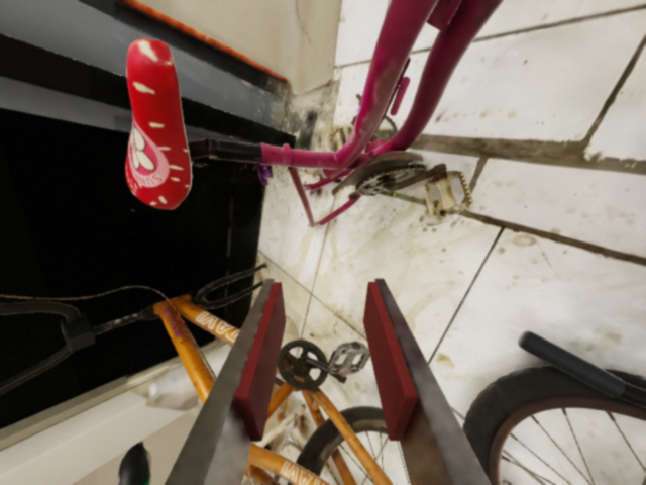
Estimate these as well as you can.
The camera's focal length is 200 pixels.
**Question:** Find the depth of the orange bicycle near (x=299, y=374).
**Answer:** 512 mm.

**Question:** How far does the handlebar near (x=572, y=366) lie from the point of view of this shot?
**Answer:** Roughly 283 mm.

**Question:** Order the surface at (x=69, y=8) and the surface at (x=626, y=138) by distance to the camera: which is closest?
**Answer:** The surface at (x=626, y=138) sits closer.

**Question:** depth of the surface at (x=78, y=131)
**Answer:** 487 mm or so.

